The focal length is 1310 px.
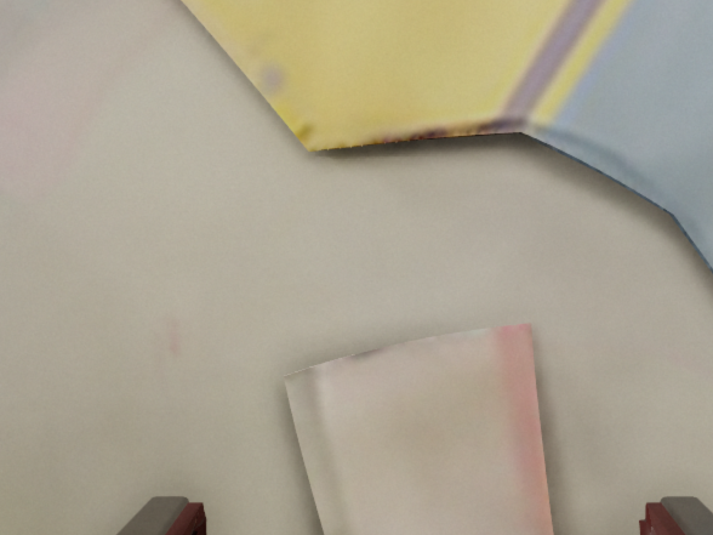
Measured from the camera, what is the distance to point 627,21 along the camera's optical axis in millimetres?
191

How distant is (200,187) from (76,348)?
0.103 feet

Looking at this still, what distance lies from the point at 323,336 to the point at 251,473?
0.024 meters

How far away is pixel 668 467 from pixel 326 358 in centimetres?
5.6

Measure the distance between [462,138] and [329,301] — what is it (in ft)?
0.106

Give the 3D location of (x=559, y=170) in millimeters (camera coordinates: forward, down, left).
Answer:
(200, -15, -31)

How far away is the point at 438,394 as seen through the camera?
198 millimetres

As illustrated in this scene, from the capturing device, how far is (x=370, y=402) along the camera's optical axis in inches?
7.74

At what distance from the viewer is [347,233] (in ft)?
0.663

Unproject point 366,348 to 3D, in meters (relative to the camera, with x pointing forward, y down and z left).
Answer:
(0.203, 0.013, -0.002)

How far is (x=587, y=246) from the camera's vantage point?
201 millimetres

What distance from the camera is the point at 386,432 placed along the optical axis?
0.644 ft

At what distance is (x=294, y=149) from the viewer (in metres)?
0.202

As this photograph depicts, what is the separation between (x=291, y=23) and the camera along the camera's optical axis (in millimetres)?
197

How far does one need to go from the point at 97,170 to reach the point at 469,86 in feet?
0.191

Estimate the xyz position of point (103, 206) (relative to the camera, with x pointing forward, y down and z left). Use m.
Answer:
(0.203, -0.009, 0.039)

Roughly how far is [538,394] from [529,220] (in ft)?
0.089

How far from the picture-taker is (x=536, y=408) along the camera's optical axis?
199 millimetres
